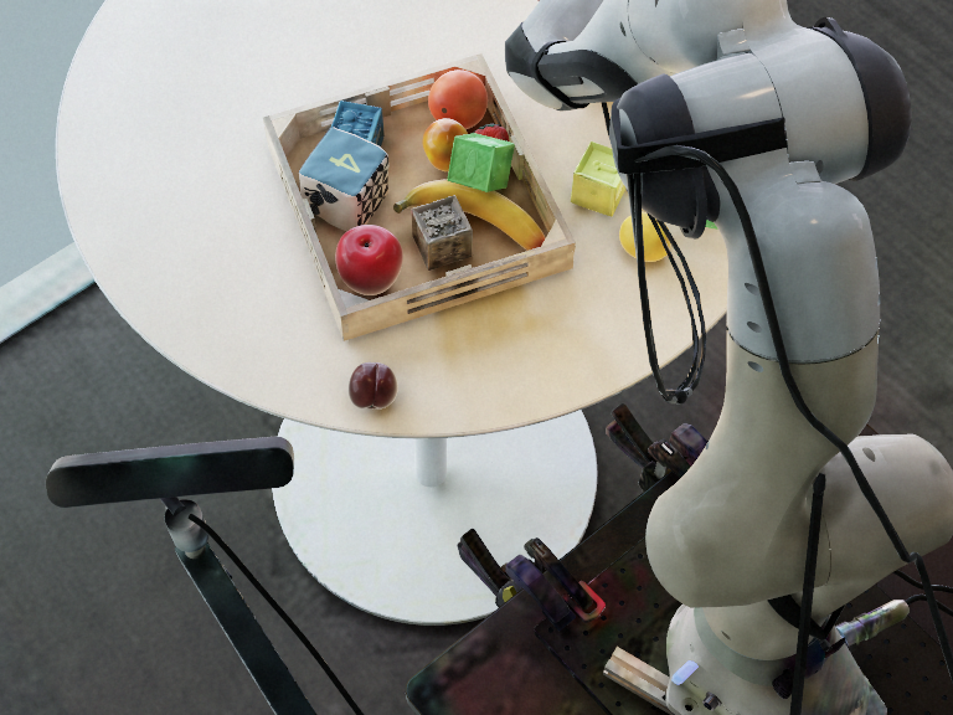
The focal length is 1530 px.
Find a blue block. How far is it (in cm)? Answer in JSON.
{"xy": [360, 173], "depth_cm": 174.5}
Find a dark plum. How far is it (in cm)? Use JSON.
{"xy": [382, 389], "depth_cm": 164.5}
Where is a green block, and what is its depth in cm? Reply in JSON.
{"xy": [478, 154], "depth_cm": 176.2}
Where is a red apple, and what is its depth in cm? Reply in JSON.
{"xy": [364, 246], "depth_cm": 170.4}
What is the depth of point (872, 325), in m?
1.096
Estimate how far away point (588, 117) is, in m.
1.878
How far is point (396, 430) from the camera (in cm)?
167.3
